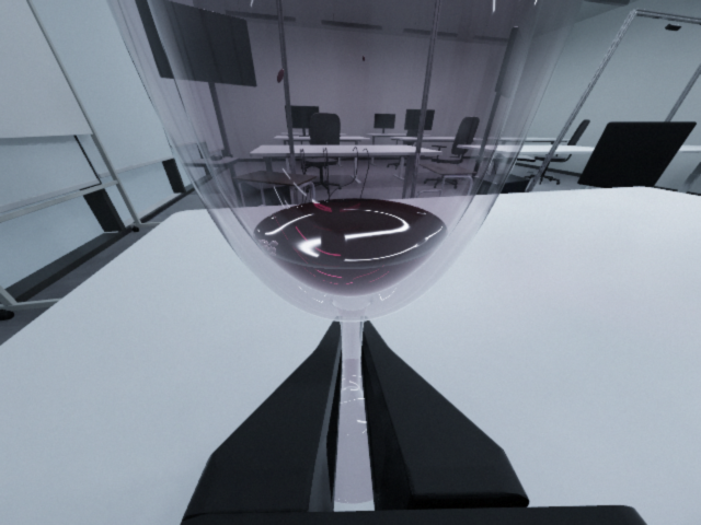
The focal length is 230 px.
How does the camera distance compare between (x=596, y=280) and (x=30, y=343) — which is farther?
(x=596, y=280)

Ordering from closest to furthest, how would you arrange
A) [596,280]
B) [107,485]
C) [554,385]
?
[107,485] → [554,385] → [596,280]

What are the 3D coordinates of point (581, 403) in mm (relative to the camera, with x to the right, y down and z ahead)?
(187, 114, 184)

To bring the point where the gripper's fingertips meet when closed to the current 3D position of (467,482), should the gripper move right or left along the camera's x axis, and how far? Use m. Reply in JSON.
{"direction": "right", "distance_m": 0.018}

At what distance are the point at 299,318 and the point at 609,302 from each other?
1.292ft

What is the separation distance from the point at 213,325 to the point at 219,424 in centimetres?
11.1

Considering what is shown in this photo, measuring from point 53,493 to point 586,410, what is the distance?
0.368m

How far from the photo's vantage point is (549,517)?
33 millimetres

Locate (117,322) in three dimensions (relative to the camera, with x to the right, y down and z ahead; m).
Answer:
(-0.259, 0.066, 0.252)

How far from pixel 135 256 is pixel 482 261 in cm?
57.6

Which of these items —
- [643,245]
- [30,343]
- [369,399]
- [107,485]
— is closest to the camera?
[369,399]

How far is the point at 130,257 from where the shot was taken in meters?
0.372

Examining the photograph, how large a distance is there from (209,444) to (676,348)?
43.9cm

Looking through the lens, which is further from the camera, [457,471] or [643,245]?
[643,245]

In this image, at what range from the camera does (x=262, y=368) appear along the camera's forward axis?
20.7 centimetres

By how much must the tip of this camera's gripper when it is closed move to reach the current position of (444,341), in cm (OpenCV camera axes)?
(9.7, 5.0, 12.0)

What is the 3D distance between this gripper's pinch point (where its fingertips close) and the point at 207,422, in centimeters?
14.8

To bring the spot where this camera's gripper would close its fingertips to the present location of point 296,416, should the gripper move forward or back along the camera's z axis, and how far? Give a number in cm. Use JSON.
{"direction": "back", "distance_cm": 6.6}

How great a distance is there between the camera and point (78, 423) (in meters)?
0.167

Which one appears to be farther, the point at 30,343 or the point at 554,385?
the point at 30,343

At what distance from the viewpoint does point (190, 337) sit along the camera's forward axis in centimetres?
23.5

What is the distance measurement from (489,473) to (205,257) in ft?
1.414

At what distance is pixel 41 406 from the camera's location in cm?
17.7

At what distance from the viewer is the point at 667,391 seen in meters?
0.193

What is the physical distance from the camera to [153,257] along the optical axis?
14.69 inches

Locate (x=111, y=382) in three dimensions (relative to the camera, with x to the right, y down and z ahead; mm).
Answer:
(-205, 103, 194)

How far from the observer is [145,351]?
22.0 cm
